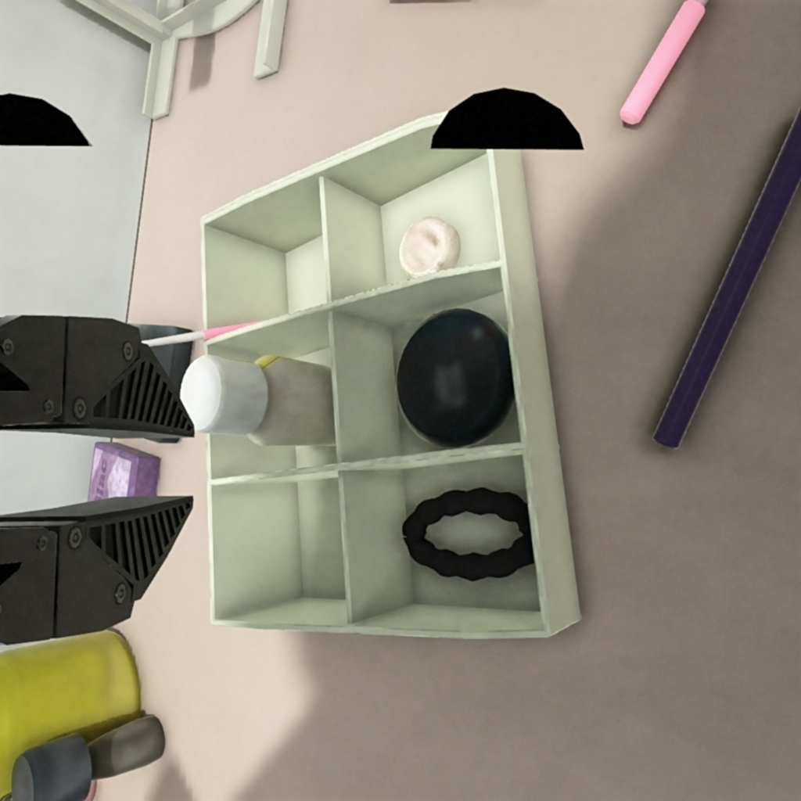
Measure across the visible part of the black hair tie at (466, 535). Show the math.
Real span ≈ 4.0 cm
Edges: (461, 490), (472, 581)
Span in pixels = √((472 − 461)² + (581 − 490)²) = 92 px
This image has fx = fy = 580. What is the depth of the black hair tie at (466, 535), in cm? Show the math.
Depth = focal length × real span / span in pixels = 580 × 4.0 / 92 = 25.2 cm
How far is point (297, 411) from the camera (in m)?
0.276
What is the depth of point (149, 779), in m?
0.430
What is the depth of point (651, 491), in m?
0.223
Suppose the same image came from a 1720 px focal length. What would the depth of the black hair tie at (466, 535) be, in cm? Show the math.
Depth = focal length × real span / span in pixels = 1720 × 4.0 / 92 = 74.8 cm
